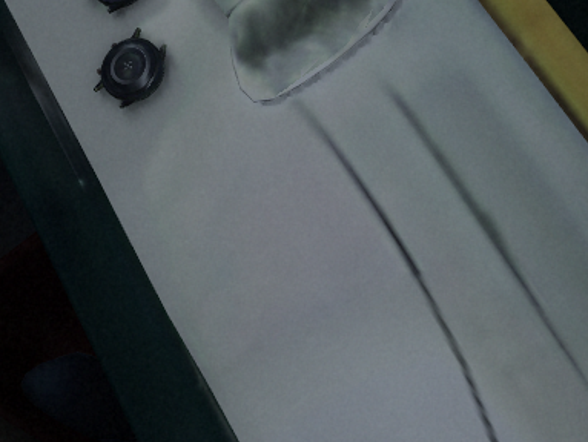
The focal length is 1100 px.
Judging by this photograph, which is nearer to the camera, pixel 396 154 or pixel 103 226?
pixel 396 154

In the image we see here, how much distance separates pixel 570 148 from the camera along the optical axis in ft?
2.381

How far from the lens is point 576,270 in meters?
0.704

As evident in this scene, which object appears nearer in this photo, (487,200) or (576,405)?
(576,405)

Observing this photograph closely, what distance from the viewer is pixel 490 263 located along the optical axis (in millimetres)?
721

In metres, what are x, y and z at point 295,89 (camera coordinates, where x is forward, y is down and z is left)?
(0.795, -0.095, -0.001)

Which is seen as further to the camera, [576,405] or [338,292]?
[338,292]

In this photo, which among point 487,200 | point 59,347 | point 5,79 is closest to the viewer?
point 487,200

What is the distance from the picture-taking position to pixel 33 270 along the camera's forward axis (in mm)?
1555

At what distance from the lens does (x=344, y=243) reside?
75.4 cm

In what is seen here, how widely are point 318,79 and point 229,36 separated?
0.254ft

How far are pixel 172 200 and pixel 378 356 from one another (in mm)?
193

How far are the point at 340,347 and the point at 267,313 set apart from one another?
2.24 inches

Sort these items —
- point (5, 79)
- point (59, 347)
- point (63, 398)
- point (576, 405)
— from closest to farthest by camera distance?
point (576, 405) → point (5, 79) → point (63, 398) → point (59, 347)

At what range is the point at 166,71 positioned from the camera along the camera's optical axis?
0.832m

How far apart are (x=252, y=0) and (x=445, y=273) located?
0.813ft

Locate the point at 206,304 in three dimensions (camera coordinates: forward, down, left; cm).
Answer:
(77.2, 5.9, 6.2)

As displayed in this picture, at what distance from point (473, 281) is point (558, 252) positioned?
0.057 metres

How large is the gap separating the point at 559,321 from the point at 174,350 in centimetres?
26.2

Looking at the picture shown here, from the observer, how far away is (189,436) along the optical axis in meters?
0.751

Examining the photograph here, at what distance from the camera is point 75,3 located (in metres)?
0.873

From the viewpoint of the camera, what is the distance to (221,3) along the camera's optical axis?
82.1 centimetres

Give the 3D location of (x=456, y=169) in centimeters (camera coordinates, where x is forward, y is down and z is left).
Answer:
(74.4, -3.5, -11.0)
